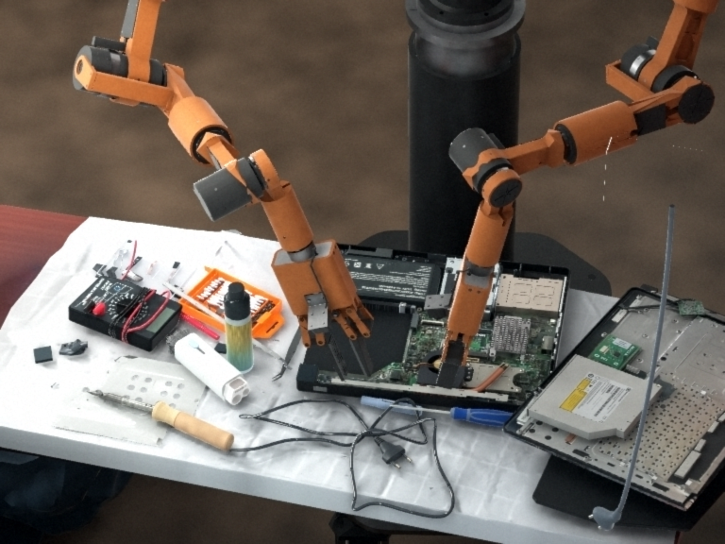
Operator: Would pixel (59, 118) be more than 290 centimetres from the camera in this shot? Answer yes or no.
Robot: yes
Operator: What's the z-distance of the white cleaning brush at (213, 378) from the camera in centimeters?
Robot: 378 centimetres
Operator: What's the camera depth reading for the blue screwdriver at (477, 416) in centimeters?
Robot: 375 centimetres
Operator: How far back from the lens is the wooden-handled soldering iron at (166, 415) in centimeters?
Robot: 375 centimetres
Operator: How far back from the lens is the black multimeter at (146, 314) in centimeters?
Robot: 388 centimetres
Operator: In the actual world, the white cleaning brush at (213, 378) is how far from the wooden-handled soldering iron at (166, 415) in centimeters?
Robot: 8 centimetres
